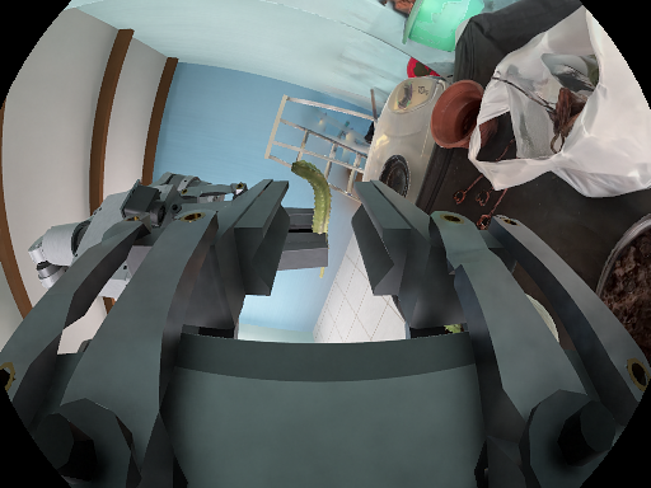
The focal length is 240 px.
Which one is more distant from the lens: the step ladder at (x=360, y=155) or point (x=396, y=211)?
step ladder at (x=360, y=155)

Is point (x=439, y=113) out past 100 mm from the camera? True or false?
True

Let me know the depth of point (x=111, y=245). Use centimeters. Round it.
3

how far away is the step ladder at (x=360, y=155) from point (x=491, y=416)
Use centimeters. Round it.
196

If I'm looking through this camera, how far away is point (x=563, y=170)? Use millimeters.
151

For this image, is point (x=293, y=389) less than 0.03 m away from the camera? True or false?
True

